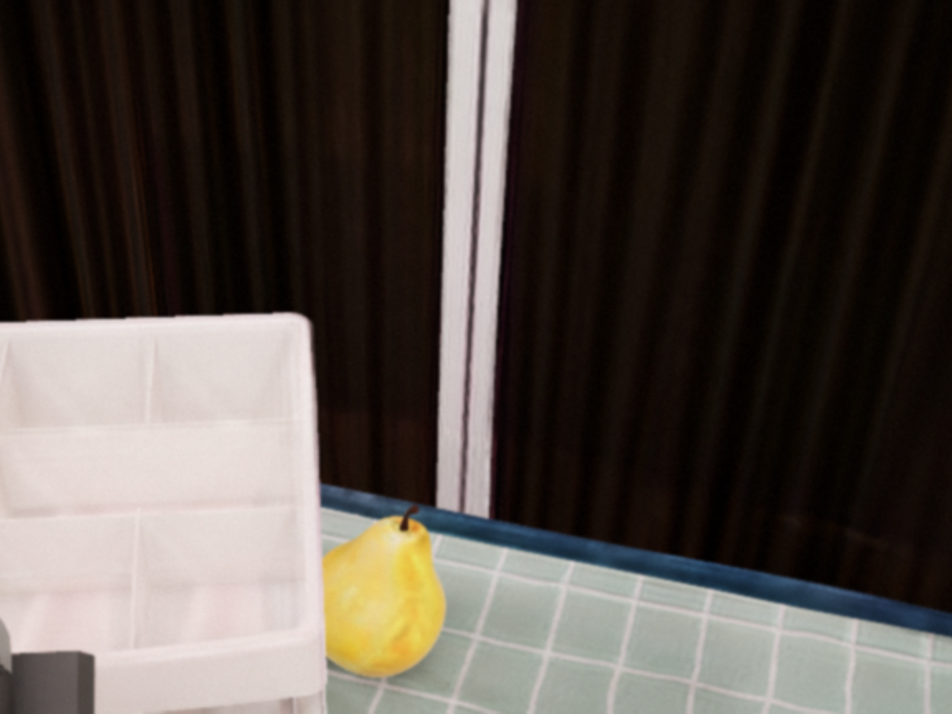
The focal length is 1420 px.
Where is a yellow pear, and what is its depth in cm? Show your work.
Pixel: (362, 610)
Edge pixels: (361, 533), (398, 673)
Apparent span = sqrt((398 - 361)**2 + (673 - 533)**2) = 145 px
Physical span ~ 7.6 cm
Distance from the camera = focal length * physical span / apparent span = 1420 * 7.6 / 145 = 74.4 cm
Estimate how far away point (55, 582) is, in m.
0.529
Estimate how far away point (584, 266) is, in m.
0.898
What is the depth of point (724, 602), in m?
0.787
